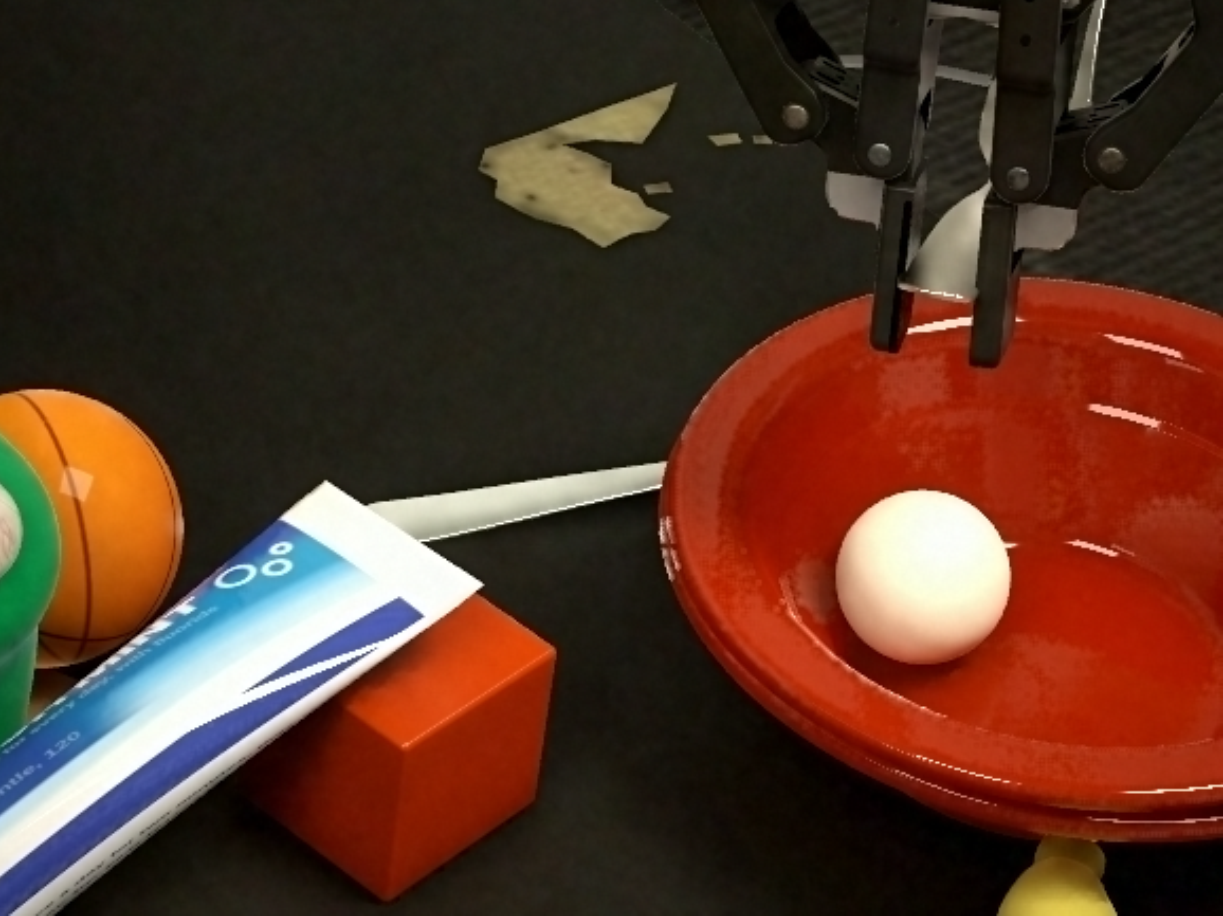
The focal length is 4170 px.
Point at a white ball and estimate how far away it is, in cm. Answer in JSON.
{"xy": [932, 597], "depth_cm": 93.1}
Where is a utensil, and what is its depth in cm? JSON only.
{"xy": [489, 502], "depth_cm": 99.2}
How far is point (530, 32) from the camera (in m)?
1.156
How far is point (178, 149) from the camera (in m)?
1.097
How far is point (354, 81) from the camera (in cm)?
112.9
